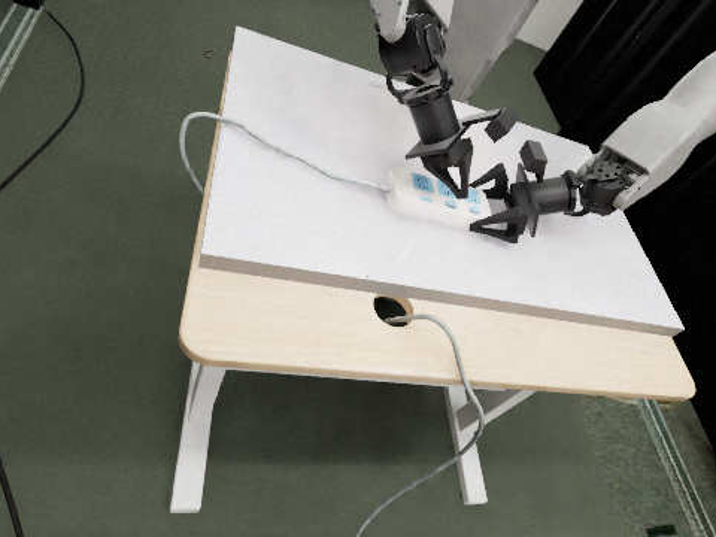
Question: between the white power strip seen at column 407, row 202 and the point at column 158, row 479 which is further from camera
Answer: The point at column 158, row 479 is the more distant one.

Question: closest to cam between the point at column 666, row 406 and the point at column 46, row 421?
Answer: The closer one is the point at column 46, row 421.

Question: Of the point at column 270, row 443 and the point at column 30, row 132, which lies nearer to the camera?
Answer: Looks like the point at column 270, row 443.

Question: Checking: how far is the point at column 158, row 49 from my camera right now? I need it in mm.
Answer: The depth is 1808mm.

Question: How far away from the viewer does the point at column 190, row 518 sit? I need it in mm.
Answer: The depth is 981mm.

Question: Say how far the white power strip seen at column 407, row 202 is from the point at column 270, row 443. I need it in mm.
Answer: Somewhere around 712mm.

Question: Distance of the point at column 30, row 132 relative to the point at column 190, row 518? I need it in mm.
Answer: roughly 1122mm

